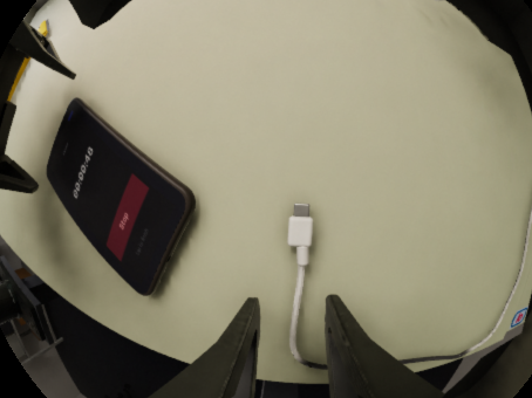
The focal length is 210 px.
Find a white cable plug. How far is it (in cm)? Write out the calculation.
Position in the image: (301, 218)
Edges: (298, 264), (302, 203)
Span in pixels = √((302 − 298)² + (264 − 203)²) = 61 px
Real span ≈ 3.3 cm
Distance from the camera = focal length × real span ÷ span in pixels = 210 × 3.3 ÷ 61 = 11.4 cm
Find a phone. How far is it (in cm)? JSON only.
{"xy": [95, 158], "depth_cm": 11.2}
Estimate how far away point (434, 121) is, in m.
0.112
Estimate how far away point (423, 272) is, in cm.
11.4
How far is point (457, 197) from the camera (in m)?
0.112
